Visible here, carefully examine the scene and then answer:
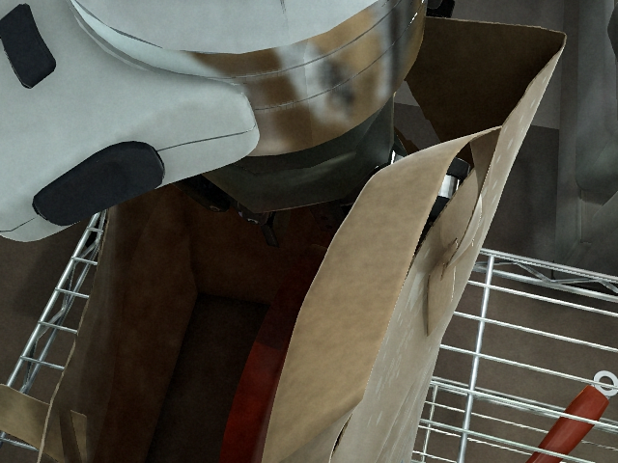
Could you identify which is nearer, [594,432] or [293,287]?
[293,287]

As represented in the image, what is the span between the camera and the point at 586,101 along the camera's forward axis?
1529mm

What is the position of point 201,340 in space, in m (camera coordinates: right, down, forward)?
(-0.082, 0.082, 0.526)

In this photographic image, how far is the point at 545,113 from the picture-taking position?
1.946 meters

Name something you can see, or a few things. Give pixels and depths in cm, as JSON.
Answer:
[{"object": "wire rack", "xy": [552, 285], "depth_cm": 58.2}]

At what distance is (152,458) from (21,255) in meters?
1.364

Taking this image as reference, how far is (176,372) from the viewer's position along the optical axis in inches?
20.18

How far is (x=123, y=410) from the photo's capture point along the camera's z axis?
43.1 centimetres

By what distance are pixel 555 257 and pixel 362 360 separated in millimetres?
1613

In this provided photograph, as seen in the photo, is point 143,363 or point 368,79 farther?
point 143,363

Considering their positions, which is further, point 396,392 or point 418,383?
point 418,383

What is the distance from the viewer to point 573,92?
1777 millimetres

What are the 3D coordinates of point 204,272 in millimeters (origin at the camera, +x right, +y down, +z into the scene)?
(-79, 31, 521)

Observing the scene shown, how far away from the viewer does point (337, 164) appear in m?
0.210

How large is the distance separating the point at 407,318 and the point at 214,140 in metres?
0.117

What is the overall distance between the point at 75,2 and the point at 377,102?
74mm

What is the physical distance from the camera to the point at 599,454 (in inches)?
57.38

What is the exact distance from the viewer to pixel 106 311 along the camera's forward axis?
286 mm
